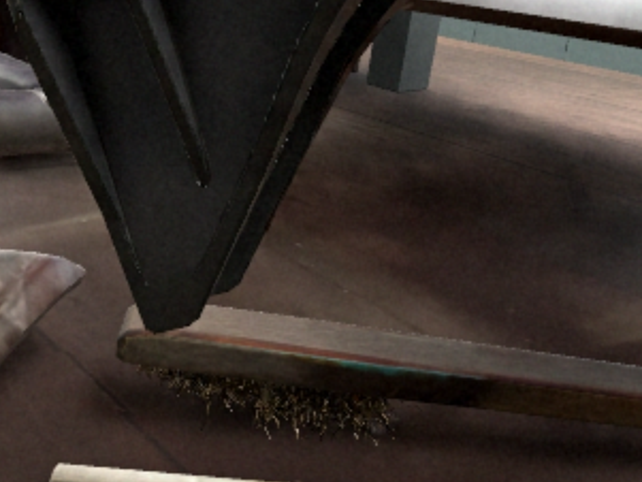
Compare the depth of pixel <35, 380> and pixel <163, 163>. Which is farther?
pixel <35, 380>

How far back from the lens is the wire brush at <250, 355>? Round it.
36 cm

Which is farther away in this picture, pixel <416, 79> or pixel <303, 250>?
pixel <416, 79>

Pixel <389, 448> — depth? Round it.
37 cm

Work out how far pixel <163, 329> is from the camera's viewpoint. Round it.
17 cm

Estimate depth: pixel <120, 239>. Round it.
17 cm

